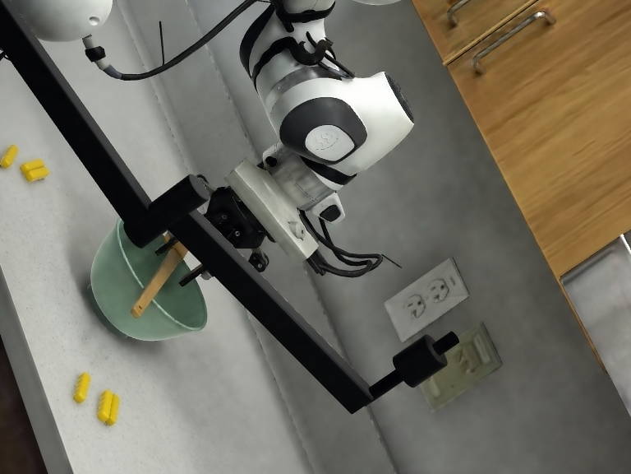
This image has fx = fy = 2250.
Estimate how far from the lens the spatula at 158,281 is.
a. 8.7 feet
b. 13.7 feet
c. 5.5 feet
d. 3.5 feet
a
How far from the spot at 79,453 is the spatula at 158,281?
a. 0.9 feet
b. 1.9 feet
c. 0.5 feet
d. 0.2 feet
a
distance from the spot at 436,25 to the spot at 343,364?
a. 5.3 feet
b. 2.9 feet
b
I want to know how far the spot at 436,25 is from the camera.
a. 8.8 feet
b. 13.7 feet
a
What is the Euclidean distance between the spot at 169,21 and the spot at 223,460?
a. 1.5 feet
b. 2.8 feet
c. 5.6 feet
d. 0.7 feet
b
